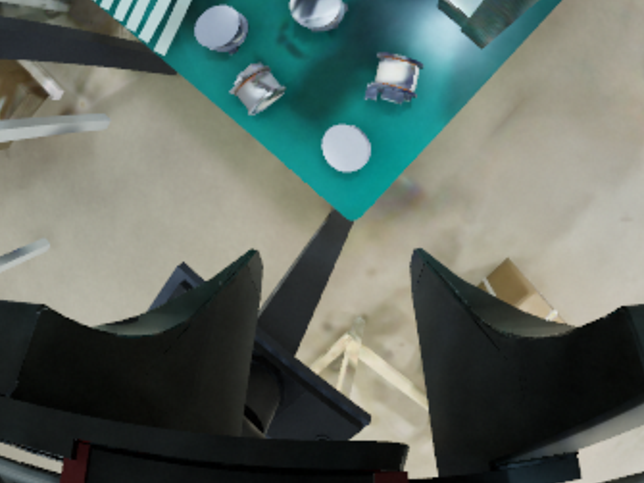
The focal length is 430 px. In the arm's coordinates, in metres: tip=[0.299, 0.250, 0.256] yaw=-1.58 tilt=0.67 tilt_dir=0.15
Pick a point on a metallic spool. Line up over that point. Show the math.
Metallic spool: at (262, 85)
Going straight down, the gripper lands at: (368, 177)
Error right in the image ~ -0.072 m
Error up in the image ~ 0.068 m
Image right, in the arm's axes = (cos(yaw), sin(yaw)) = (cos(-1.58), sin(-1.58)) = (-0.009, -1.000)
Image up, in the arm's axes = (-sin(yaw), cos(yaw)) = (1.000, -0.009)
Move = error right * image right + error up * image up = -0.072 * (-0.009, -1.000) + 0.068 * (1.000, -0.009) = (0.069, 0.071) m
New position = tip + move = (0.299, 0.250) + (0.069, 0.071) = (0.368, 0.321) m
Length of the move = sqrt(0.069**2 + 0.071**2) = 0.099 m
Lined up to begin with (within 0.02 m)? 0.099 >= 0.02, so no
